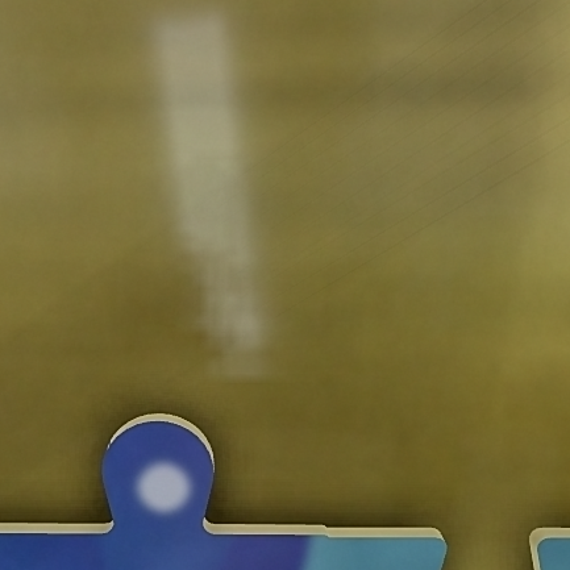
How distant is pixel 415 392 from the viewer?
0.09 meters

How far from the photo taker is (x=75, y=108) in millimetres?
85

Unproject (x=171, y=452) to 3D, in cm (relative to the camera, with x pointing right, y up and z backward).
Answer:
(-0.9, -1.4, -7.6)

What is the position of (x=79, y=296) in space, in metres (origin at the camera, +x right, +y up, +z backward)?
(-0.020, -0.001, -0.088)

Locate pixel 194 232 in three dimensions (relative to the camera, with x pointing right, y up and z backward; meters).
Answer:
(-0.009, 0.005, -0.088)

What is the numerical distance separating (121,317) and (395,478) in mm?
32

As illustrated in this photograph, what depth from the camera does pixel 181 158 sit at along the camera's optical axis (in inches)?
3.40

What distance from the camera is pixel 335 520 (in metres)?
0.09

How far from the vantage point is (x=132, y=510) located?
0.252ft

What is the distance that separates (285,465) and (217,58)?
4.0 cm

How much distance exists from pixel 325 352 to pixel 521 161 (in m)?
0.03

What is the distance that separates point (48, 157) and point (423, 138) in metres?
0.04

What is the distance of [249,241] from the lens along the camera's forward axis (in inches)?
3.47

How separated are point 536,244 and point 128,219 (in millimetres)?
39

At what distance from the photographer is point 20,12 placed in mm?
84

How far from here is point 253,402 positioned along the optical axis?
9.1 centimetres

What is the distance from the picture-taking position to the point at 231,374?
90 mm
